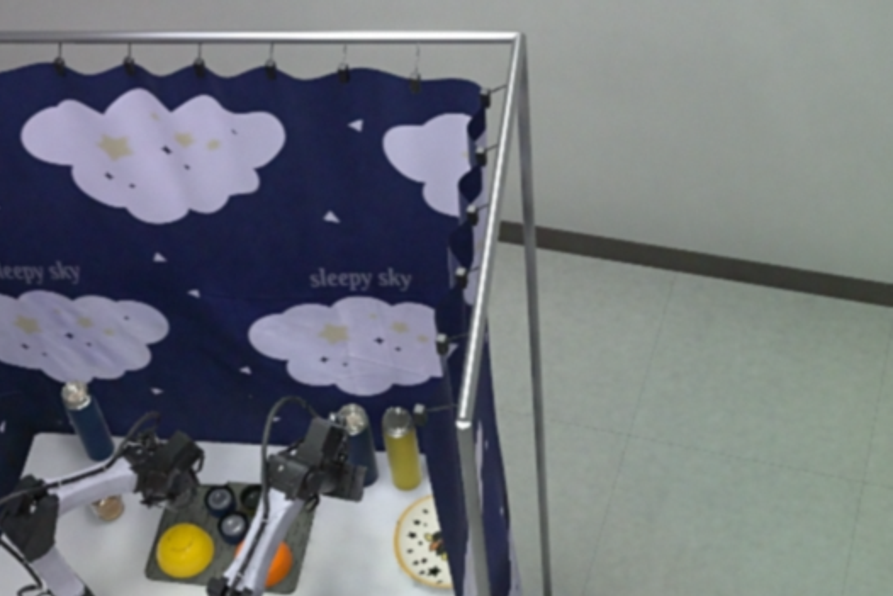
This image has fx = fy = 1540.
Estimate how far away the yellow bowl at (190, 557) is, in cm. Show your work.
Physical size ≈ 11.1 cm
Edge pixels: (158, 550), (213, 550)
Apparent size = 213 - 158 = 55 px
Depth = focal length * physical size / apparent size = 1540 * 11.1 / 55 = 310.8 cm
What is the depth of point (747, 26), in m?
3.647
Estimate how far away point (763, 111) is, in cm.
383.7
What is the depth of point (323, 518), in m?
3.170
